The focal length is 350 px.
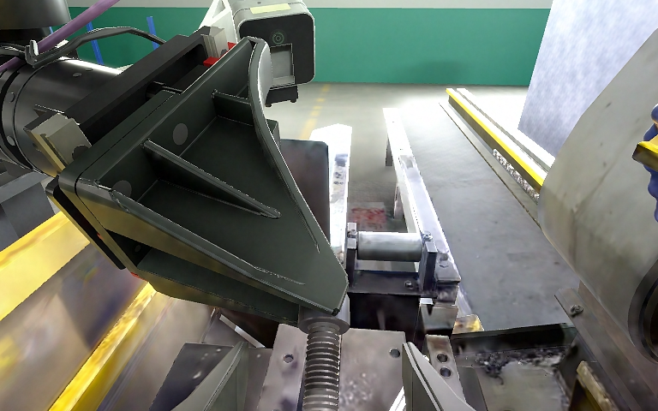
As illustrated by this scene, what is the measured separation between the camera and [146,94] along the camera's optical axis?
0.135 metres

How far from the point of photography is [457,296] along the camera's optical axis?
0.980 metres

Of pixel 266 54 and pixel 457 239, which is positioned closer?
pixel 266 54

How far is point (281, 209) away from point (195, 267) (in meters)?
0.041

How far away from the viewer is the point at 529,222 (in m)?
1.227

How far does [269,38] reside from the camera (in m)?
0.181

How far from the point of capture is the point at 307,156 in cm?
50.6

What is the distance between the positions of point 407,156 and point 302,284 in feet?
3.222

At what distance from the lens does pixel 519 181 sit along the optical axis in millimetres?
1473

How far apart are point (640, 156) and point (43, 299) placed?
43.0 centimetres

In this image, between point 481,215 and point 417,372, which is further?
point 481,215

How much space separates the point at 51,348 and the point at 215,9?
0.341 meters

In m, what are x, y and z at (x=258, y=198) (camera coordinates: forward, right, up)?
(0.119, -0.024, 0.002)

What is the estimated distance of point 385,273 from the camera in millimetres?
669

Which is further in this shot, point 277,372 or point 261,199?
point 277,372

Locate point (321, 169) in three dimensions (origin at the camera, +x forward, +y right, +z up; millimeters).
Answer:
(512, -11, 54)

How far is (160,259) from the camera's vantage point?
131 millimetres
